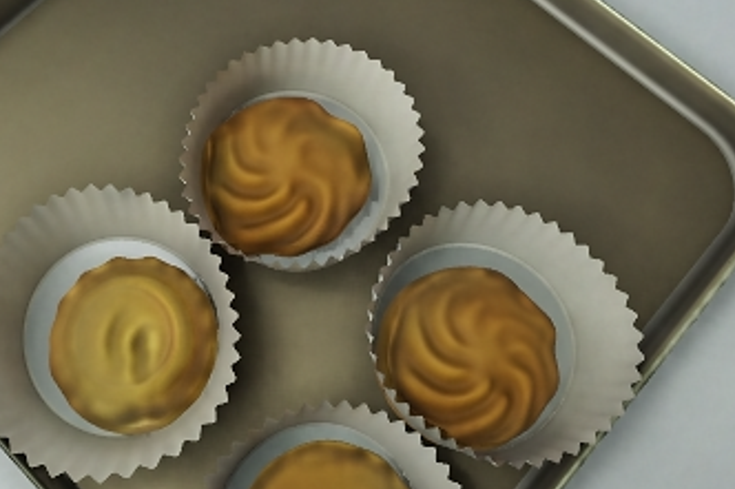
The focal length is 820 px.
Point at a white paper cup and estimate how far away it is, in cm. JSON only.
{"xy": [94, 240], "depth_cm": 20.9}
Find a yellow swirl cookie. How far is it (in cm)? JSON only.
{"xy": [142, 313], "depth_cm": 19.0}
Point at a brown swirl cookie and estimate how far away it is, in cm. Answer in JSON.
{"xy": [273, 164], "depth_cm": 20.2}
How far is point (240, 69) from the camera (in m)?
0.206
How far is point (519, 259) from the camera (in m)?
0.207
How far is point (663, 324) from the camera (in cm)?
20.4
